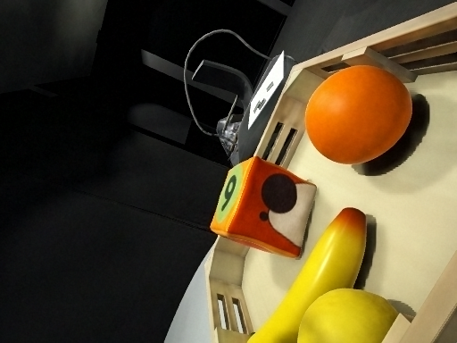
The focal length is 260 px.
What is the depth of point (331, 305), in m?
0.133
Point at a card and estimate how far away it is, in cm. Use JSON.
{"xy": [275, 76], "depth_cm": 113.2}
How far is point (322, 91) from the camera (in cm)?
18.3
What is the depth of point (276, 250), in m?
0.250
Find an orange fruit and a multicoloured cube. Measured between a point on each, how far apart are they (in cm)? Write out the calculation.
Orange fruit: at (341, 119), depth ≈ 17.1 cm
Multicoloured cube: at (261, 222), depth ≈ 24.4 cm
Offset across the image ≈ 9.1 cm
Depth offset = 24.4 - 17.1 = 7.3 cm
Total distance = sqrt(offset across the image^2 + depth offset^2) = sqrt(9.1^2 + 7.3^2) = 11.7 cm
